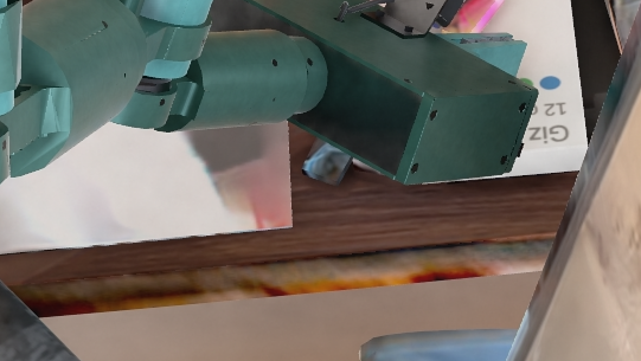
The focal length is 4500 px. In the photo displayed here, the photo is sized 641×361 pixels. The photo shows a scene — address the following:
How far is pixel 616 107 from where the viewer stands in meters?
2.06

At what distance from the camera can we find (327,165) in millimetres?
2247

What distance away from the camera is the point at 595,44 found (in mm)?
2271

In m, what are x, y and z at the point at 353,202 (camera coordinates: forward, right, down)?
(2.236, 0.016, 0.011)

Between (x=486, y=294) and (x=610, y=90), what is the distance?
3.463 ft

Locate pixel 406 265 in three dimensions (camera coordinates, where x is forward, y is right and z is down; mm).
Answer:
(2219, 43, 42)

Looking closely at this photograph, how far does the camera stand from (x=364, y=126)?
206.0 cm

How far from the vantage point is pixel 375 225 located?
2224 mm

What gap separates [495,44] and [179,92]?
25.6 centimetres

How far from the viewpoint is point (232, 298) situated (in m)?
2.23

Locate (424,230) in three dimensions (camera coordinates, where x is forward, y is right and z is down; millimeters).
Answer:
(2218, 51, 24)

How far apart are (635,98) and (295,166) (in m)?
0.27

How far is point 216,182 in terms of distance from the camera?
7.391 ft

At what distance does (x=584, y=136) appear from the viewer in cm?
220.3

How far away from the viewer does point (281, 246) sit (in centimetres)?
222.0
